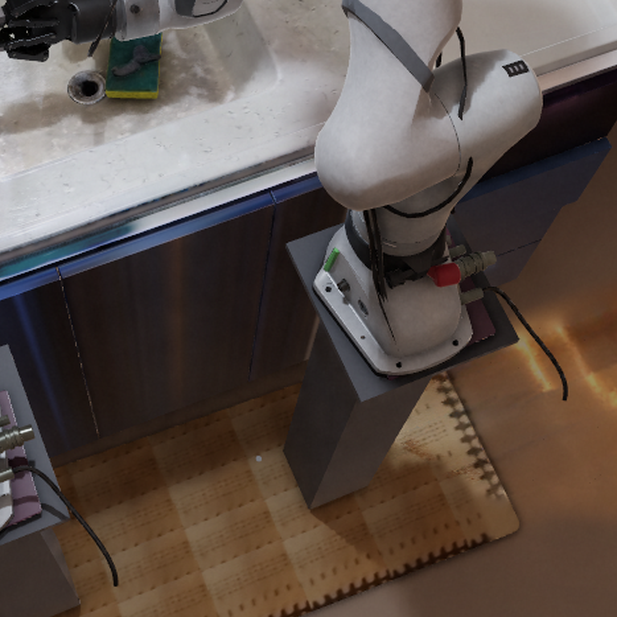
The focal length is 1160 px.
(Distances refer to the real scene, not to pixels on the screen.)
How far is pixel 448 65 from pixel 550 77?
54.2cm

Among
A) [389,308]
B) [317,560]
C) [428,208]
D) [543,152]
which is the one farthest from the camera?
[317,560]

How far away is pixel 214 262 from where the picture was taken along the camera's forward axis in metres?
1.669

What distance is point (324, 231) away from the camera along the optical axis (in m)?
1.540

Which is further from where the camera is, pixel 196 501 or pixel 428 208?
pixel 196 501

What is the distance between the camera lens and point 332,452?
75.87 inches

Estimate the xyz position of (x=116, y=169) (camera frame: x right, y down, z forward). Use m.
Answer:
(-0.260, -0.188, 1.559)

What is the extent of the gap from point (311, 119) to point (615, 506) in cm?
119.4

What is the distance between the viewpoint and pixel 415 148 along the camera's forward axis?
1.146m

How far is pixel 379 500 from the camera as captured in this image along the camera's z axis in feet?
7.661

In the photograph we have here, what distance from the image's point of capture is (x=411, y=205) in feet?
4.224

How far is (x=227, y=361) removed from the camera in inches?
82.56

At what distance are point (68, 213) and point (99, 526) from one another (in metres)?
0.942

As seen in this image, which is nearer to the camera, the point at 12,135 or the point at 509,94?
the point at 509,94

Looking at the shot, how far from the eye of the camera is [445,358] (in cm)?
146.8

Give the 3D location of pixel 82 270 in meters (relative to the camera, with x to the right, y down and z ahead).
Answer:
(-0.298, -0.051, 1.514)

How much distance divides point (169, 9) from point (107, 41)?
0.303m
